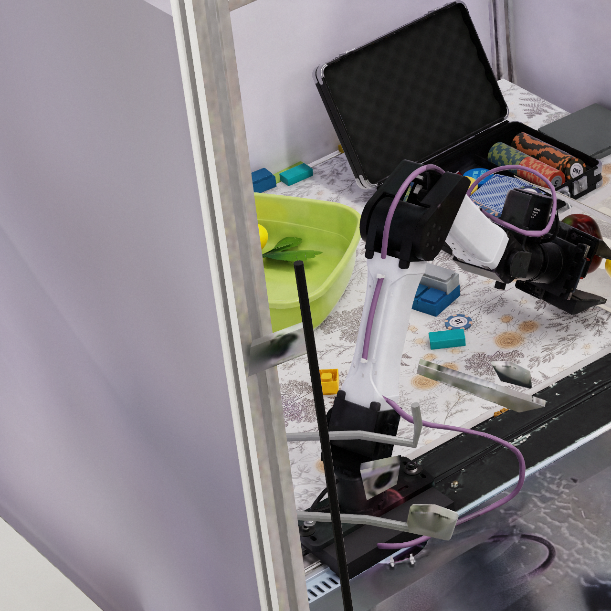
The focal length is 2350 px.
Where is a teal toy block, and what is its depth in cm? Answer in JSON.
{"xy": [301, 170], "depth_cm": 376.8}
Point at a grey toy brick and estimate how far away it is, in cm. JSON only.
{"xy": [432, 279], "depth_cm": 342.6}
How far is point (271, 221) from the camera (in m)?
3.599
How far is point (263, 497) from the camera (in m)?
2.467
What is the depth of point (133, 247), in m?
2.505
